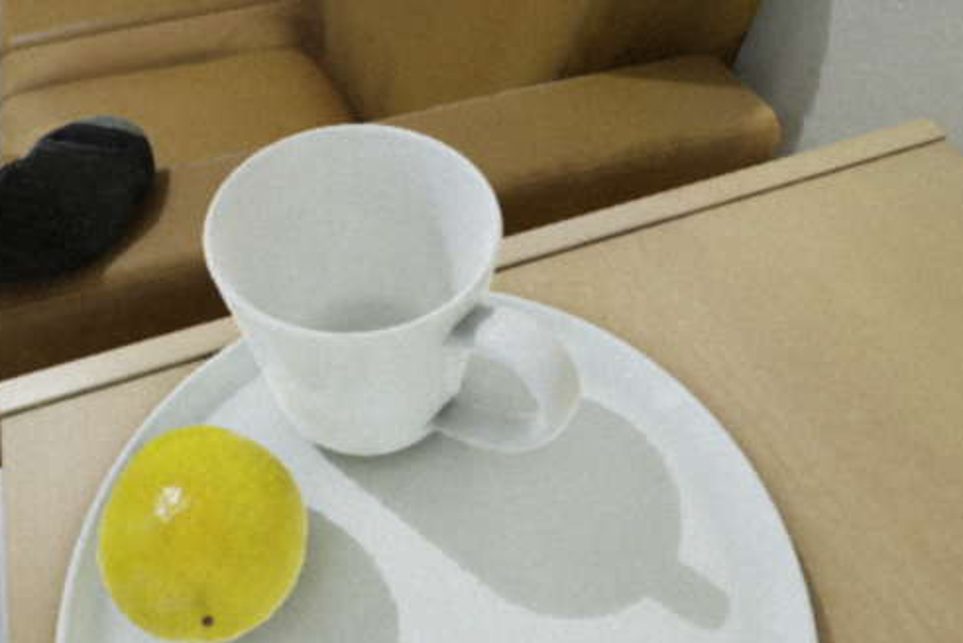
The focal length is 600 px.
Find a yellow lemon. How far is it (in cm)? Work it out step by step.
Location: (185, 504)
Edges: (159, 640), (246, 436)
Apparent span = sqrt((246 - 159)^2 + (640 - 436)^2) = 222 px
Physical span ≈ 6.6 cm
Depth = focal length * physical span / apparent span = 600 * 6.6 / 222 = 17.8 cm
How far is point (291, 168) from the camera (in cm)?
21.1
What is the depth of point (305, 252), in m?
0.242
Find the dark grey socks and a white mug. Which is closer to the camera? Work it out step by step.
Dark grey socks: at (2, 236), depth ≈ 32.5 cm
White mug: at (339, 236), depth ≈ 24.4 cm
Compare the depths: 24.4 < 32.5
Answer: white mug
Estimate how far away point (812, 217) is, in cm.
33.1
